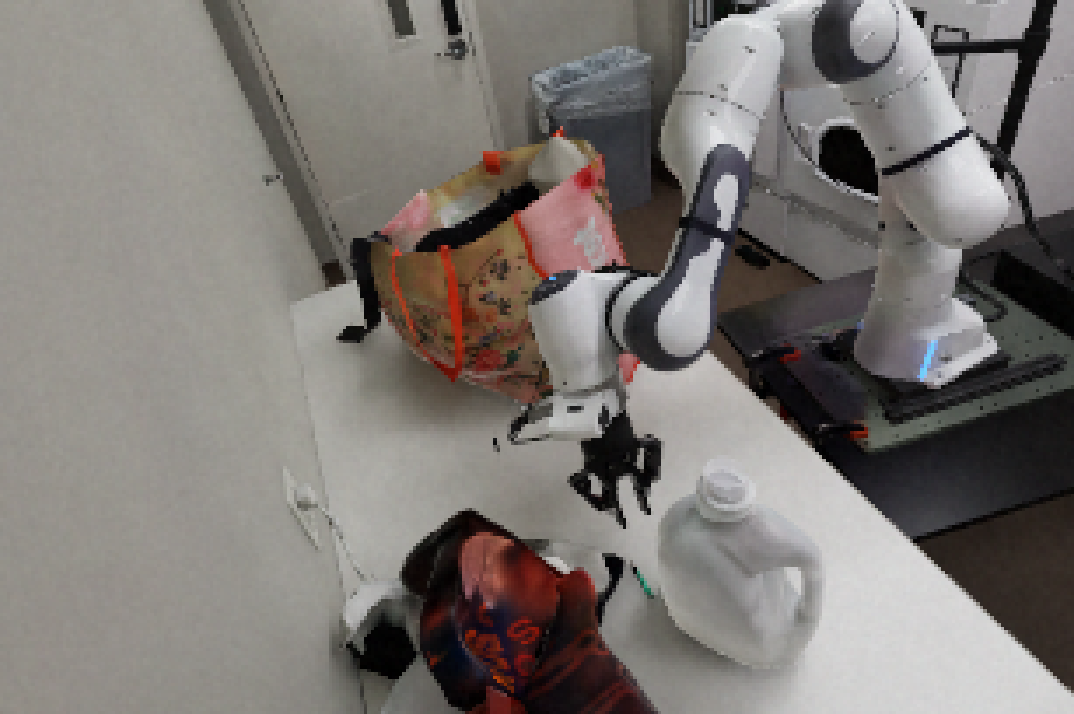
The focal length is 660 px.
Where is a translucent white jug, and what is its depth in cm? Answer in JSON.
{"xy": [743, 547], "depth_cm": 68.2}
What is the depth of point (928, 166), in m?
0.877
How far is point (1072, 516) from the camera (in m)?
1.807
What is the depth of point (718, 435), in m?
1.095
